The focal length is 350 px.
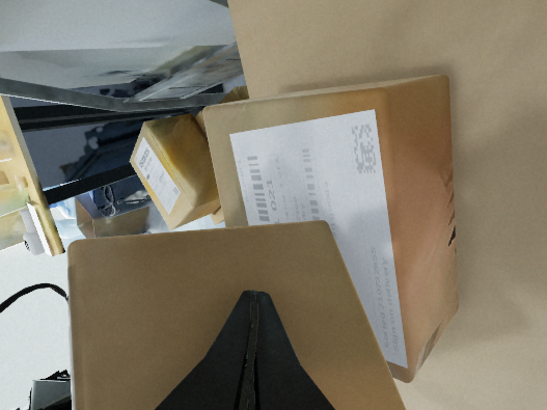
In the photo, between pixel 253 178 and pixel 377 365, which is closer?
pixel 377 365

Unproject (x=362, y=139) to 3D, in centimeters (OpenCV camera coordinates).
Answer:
(2.9, -2.2, 11.7)

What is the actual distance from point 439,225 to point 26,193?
3.546ft

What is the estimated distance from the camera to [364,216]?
12.7 cm

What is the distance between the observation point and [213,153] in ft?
0.578

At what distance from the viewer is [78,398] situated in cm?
7.5

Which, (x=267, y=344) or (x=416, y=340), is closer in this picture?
(x=267, y=344)

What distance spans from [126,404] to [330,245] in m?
0.080

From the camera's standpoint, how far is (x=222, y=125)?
0.164m

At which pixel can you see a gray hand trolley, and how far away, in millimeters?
(195, 74), 554 millimeters

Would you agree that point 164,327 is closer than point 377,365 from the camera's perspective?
Yes

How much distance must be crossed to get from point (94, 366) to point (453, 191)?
15.1 cm

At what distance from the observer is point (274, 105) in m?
0.139

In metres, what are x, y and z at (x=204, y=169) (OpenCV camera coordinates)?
(-0.118, -0.061, 0.602)

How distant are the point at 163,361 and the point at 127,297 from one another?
0.019 meters

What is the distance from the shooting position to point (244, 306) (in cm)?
8.5

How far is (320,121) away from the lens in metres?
0.126

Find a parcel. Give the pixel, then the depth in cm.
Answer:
[180, 176], 56.9 cm

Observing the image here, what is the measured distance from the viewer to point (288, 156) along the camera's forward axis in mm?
142
